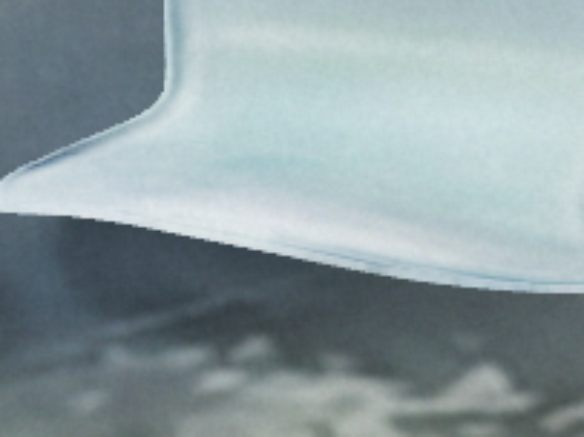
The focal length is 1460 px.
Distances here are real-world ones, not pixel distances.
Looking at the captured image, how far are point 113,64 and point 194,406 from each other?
5.9cm

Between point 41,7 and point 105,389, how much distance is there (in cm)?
7.1

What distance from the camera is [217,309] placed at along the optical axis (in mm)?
142

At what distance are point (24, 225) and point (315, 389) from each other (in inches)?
1.48

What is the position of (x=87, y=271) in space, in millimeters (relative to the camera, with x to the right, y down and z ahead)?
(-20, 5, 146)

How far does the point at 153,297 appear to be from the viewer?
0.470ft

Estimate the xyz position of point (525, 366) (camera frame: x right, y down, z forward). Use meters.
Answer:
(0.022, 0.014, 0.137)

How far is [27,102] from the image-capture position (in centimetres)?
17.0

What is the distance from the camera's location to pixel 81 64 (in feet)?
0.582

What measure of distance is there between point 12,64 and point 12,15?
1.2 cm

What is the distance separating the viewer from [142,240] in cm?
15.1

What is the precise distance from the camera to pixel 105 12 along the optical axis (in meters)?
0.188

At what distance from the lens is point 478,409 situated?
0.132 m

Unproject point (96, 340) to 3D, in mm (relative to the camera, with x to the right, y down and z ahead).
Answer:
(-18, 11, 138)

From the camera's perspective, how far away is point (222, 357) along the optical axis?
137 millimetres

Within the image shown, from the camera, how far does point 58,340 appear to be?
13.8 cm
